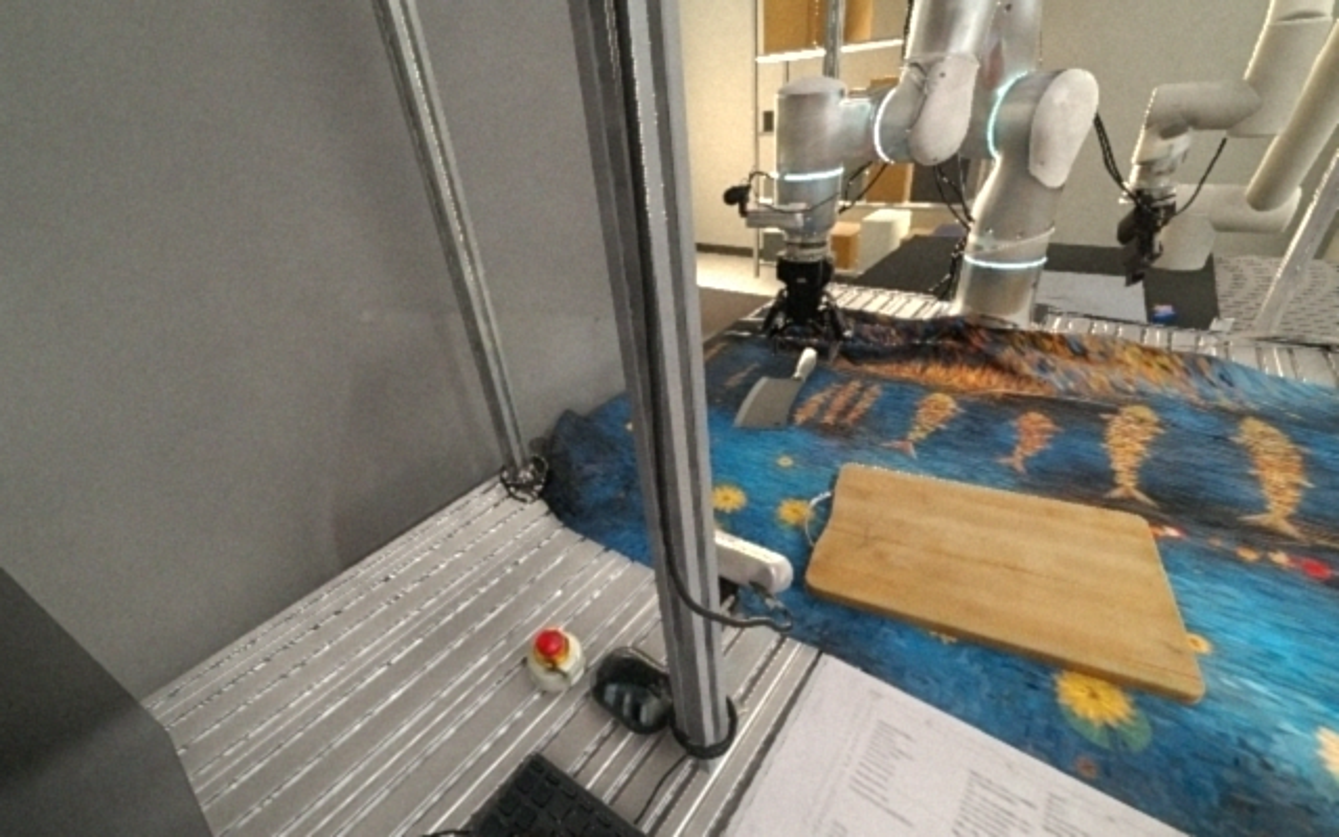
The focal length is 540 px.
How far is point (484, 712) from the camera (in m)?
0.51
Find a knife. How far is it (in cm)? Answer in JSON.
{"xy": [779, 392], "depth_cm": 96.4}
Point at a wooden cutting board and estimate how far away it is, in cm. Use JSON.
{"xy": [1013, 561], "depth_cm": 58.1}
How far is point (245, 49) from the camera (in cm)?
51.1
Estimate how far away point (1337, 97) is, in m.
1.15
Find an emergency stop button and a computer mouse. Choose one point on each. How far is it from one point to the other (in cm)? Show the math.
Emergency stop button: at (561, 664), depth ≈ 51.6 cm
Computer mouse: at (628, 668), depth ≈ 49.7 cm
Offset in the image plane ≈ 6.5 cm
Depth offset = 51.6 - 49.7 = 1.9 cm
Total distance = sqrt(offset in the image plane^2 + depth offset^2) = sqrt(6.5^2 + 1.9^2) = 6.8 cm
